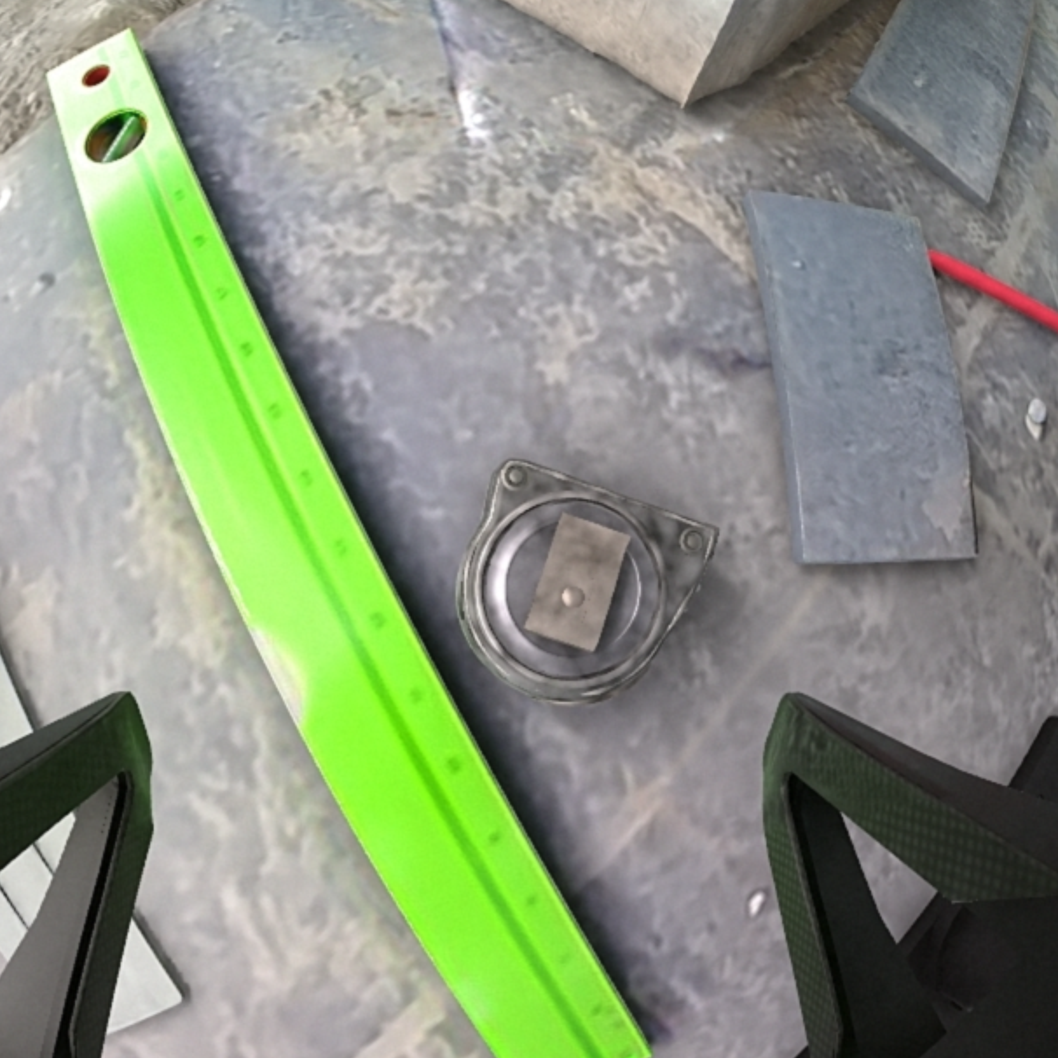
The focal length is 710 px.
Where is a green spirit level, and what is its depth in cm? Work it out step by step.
Pixel: (175, 267)
Opposite edges: (242, 617), (375, 549)
Size in the image = √((375 - 242)² + (617 - 549)²) = 149 px
True size ≈ 4.8 cm
Depth = focal length · true size / size in the image = 710 · 4.8 / 149 = 22.9 cm
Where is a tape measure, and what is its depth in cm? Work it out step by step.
Pixel: (552, 592)
Opposite edges: (462, 556), (673, 629)
Size in the image = √((673 - 462)² + (629 - 556)²) = 223 px
True size ≈ 6.7 cm
Depth = focal length · true size / size in the image = 710 · 6.7 / 223 = 21.3 cm
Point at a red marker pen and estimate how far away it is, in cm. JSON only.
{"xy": [1036, 309], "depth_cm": 25.3}
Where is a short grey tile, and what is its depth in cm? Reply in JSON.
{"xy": [893, 487], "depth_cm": 23.5}
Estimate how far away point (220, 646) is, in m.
0.232
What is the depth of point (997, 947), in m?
0.168
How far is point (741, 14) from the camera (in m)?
0.220
